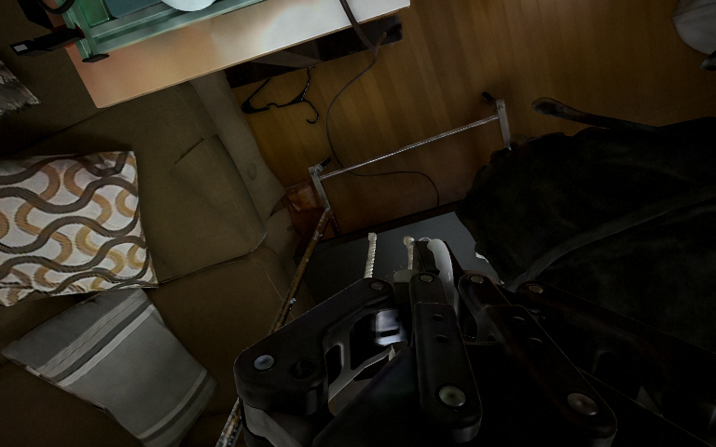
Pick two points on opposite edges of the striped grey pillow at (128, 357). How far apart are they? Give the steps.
True size ≈ 58.6 cm
Endpoints: (58, 312), (205, 407)
Size in pixels = sqrt((205 - 58)^2 + (407 - 312)^2) = 175 px
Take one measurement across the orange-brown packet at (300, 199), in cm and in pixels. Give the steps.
True size ≈ 11.8 cm
Endpoints: (296, 184), (304, 210)
Size in pixels = sqrt((304 - 296)^2 + (210 - 184)^2) = 27 px
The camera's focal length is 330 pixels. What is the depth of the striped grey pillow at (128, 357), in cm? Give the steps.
Distance from the camera = focal length * true size / size in pixels = 330 * 58.6 / 175 = 110.5 cm
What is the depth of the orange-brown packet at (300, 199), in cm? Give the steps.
Distance from the camera = focal length * true size / size in pixels = 330 * 11.8 / 27 = 144.2 cm
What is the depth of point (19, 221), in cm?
86.6
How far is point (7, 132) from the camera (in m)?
0.97
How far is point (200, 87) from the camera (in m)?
1.07
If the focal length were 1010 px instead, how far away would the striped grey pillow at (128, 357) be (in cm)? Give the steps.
Distance from the camera = focal length * true size / size in pixels = 1010 * 58.6 / 175 = 338.2 cm
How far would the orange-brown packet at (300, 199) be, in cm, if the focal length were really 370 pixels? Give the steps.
Distance from the camera = focal length * true size / size in pixels = 370 * 11.8 / 27 = 161.7 cm
